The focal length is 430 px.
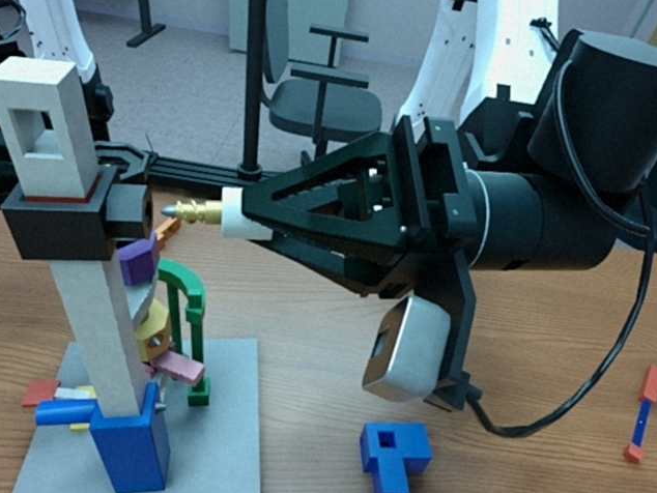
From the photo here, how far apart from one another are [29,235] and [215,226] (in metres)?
0.484

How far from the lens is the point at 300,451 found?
0.425 metres

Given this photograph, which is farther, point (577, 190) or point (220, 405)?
point (220, 405)

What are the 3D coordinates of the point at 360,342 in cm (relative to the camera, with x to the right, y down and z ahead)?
(3.9, 11.9, 53.9)

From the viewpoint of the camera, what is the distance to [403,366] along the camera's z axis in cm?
17.7

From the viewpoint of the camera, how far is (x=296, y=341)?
0.526m

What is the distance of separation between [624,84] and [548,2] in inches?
6.75

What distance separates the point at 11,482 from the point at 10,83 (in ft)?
1.216

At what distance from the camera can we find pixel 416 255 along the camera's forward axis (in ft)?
0.656

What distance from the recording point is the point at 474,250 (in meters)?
0.225

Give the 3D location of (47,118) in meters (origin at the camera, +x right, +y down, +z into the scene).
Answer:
(-0.169, -0.077, 0.259)

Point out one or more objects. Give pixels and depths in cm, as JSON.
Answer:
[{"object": "screw", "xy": [200, 212], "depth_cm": 21.4}, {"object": "black bracket", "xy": [121, 202], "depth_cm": 20.0}, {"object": "long grey beam", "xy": [77, 173], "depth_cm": 18.2}]

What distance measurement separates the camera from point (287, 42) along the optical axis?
5.975 ft

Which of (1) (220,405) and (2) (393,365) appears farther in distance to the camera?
(1) (220,405)

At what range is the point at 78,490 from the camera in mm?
361

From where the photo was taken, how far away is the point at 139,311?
290 millimetres

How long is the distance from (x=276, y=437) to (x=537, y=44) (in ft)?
1.342
